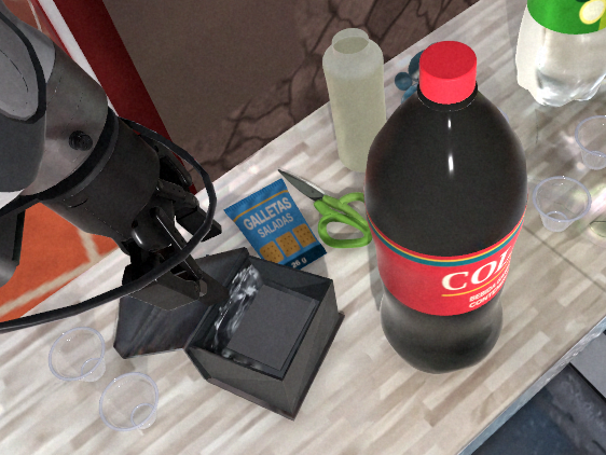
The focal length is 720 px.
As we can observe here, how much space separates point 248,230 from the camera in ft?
2.415

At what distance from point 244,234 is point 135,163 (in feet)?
0.918

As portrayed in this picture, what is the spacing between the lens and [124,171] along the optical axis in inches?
18.11

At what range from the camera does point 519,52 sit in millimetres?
747

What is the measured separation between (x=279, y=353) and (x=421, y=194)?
10.10 inches

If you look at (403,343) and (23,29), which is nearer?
(23,29)

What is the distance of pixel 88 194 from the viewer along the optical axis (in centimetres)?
45.1

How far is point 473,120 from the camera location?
0.397 m

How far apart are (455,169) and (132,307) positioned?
1.365 ft

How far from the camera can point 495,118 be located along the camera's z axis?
41.1 centimetres

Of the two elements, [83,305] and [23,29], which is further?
[23,29]

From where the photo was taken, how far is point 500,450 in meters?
0.693

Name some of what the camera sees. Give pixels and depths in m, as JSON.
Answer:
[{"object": "black box", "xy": [260, 388], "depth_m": 0.614}, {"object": "cream squeeze bottle", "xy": [349, 109], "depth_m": 0.686}, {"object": "clear plastic cup", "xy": [604, 132], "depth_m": 0.721}, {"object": "soda bottle", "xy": [568, 21], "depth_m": 0.668}, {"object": "dark cola bottle", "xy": [448, 262], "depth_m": 0.449}]

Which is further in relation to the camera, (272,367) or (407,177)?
(272,367)

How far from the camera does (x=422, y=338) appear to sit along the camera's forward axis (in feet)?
1.861

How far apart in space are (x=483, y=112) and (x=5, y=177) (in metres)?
0.250

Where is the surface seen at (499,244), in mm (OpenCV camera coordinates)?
(123, 10, 447)

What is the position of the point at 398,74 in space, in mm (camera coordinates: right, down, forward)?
(108, -172, 812)
